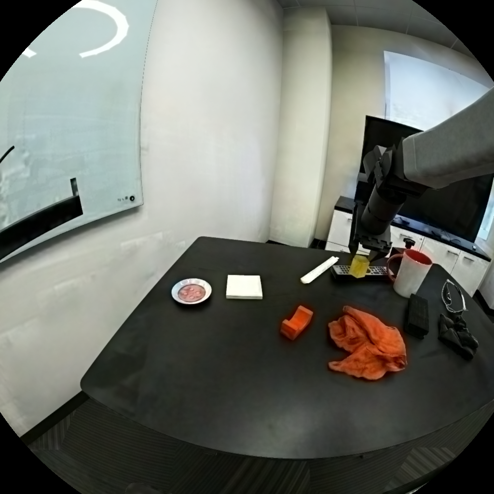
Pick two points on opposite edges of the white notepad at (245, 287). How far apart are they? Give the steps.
Real size ≈ 7.8 cm
Edges: (226, 287), (261, 287)
Size in the image = 261 - 226 = 35 px
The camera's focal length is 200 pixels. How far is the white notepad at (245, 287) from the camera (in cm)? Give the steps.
Distance = focal length × real size / size in the image = 200 × 7.8 / 35 = 44.6 cm
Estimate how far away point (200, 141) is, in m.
1.06
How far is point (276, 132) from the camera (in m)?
1.88
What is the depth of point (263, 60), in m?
1.26
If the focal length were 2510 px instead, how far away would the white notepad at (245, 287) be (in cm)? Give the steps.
Distance = focal length × real size / size in the image = 2510 × 7.8 / 35 = 559.4 cm
